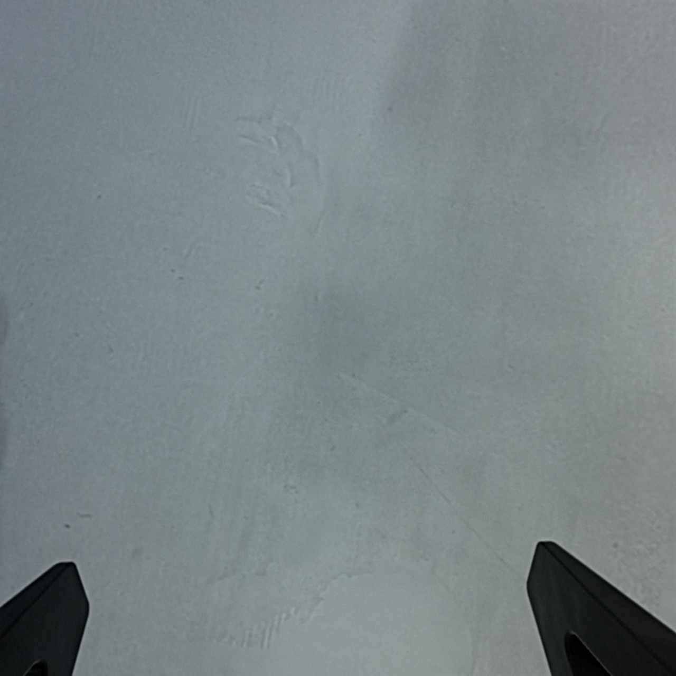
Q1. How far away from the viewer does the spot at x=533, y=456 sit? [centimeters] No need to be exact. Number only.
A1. 19

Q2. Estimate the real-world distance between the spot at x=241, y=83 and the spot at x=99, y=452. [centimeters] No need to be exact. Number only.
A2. 20

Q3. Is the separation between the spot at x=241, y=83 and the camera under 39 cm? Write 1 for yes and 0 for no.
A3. 1

